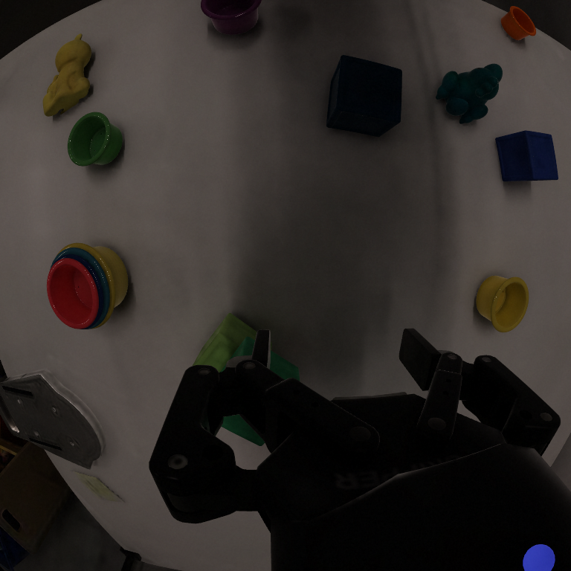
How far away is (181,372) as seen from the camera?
0.30m

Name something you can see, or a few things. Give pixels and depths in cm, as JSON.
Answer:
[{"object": "red cup", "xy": [64, 279], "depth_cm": 23.1}, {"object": "yellow toy", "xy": [68, 86], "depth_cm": 19.0}, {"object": "small yellow cup", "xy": [513, 296], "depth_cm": 26.9}, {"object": "grey metal plate", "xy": [76, 438], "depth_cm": 31.0}, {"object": "large yellow cup", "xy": [114, 263], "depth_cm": 24.8}, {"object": "dark blue block", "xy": [360, 106], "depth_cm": 18.8}]

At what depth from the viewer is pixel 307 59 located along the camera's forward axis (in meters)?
0.22

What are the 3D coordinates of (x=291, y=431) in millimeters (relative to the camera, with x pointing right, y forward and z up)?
(2, 98, -55)

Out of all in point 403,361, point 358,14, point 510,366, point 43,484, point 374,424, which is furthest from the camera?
point 43,484

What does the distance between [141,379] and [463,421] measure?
333 mm

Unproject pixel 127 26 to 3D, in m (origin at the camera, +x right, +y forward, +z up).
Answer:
(-0.185, 0.197, 0.304)

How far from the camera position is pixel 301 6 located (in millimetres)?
202

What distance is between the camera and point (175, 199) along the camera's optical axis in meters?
0.25

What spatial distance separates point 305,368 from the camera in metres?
0.30

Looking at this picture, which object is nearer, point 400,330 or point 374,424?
point 374,424

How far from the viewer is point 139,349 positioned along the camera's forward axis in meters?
0.29

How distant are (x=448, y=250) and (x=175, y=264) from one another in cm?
28.8

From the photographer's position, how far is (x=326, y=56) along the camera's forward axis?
0.22m

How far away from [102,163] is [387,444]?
0.32m

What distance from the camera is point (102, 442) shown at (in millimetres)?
317

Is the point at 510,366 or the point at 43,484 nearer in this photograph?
the point at 510,366

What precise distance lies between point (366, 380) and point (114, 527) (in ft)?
2.28
